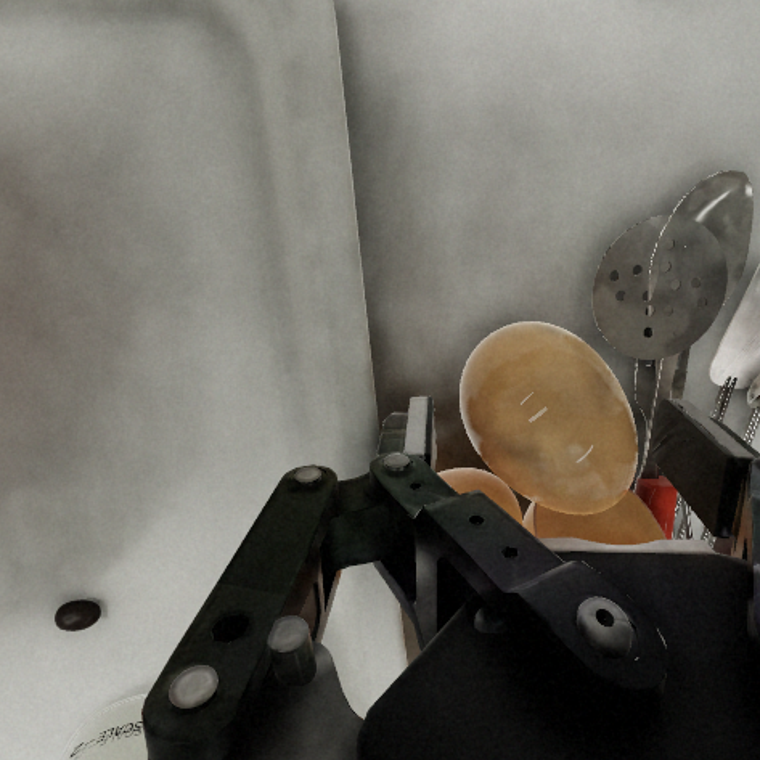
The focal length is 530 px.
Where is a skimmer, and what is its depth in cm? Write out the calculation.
Position in the image: (688, 248)
Endpoints: (606, 340), (712, 234)
Size in the image = √((712 - 606)² + (340 - 234)²) = 150 px
Physical size ≈ 4.7 cm
Depth = focal length · physical size / size in the image = 530 · 4.7 / 150 = 16.6 cm
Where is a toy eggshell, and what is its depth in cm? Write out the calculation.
Position in the image: (518, 392)
Endpoints: (478, 345), (625, 493)
Size in the image = √((625 - 478)² + (493 - 345)²) = 209 px
Physical size ≈ 5.8 cm
Depth = focal length · physical size / size in the image = 530 · 5.8 / 209 = 14.7 cm
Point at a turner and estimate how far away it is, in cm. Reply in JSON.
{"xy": [754, 309], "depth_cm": 18.1}
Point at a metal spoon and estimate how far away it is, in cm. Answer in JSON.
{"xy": [727, 208], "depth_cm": 16.5}
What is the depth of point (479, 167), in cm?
15.8
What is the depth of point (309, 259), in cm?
12.7
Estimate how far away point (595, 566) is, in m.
0.088
